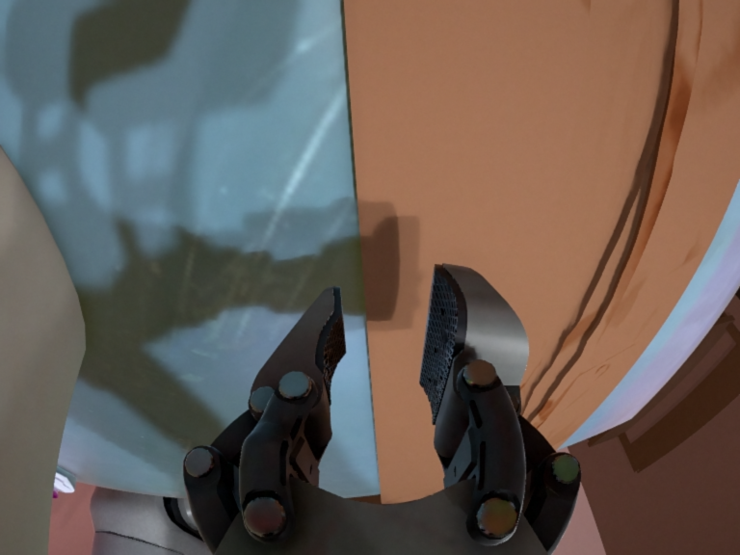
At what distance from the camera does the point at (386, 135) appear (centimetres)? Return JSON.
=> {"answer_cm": 10.4}
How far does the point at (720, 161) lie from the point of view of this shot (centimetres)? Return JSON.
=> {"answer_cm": 11.7}
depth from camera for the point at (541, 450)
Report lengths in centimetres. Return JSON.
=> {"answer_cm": 7.6}
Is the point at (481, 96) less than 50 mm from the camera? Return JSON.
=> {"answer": false}
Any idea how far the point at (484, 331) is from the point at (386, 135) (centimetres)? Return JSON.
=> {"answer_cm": 6.6}
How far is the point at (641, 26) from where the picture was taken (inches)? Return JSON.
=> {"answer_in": 3.0}
